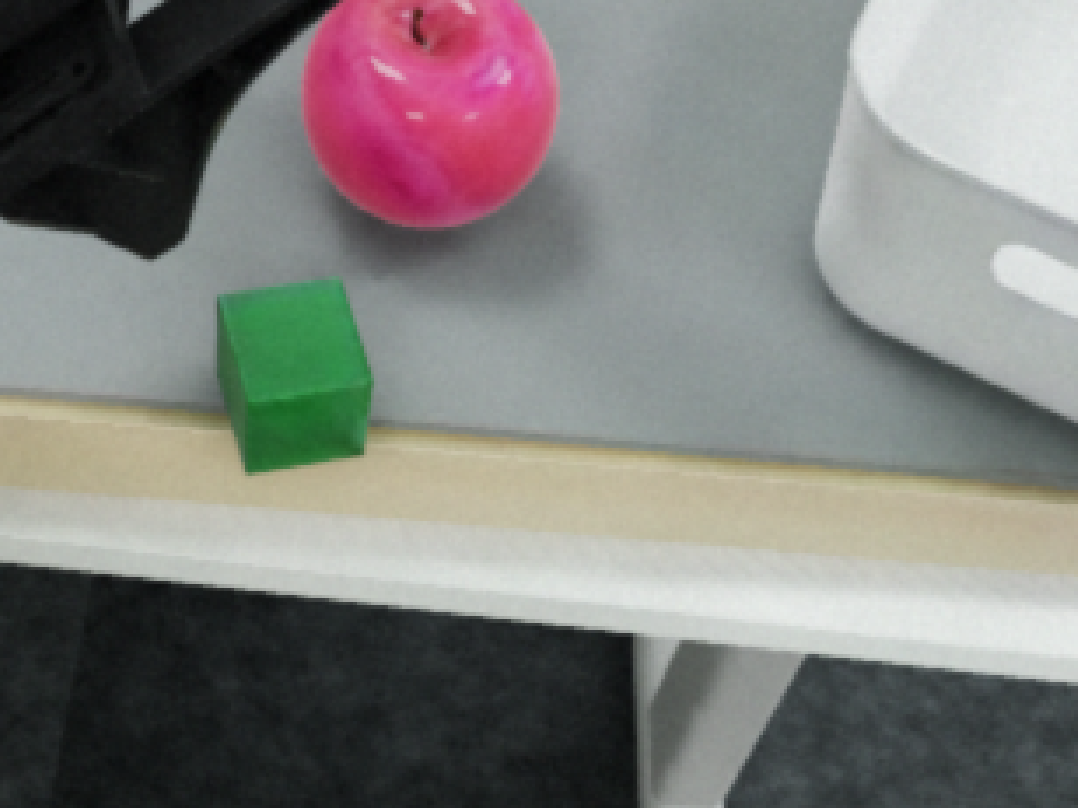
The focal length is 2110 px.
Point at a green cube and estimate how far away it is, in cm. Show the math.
Location: (295, 341)
Edge pixels: (280, 285), (310, 465)
Size in pixels = sqrt((310 - 280)**2 + (465 - 285)**2) = 182 px
True size ~ 5.5 cm
Depth = focal length * true size / size in pixels = 2110 * 5.5 / 182 = 63.8 cm
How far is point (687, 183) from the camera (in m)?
0.718
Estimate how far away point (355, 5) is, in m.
0.654
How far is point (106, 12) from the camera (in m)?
0.462
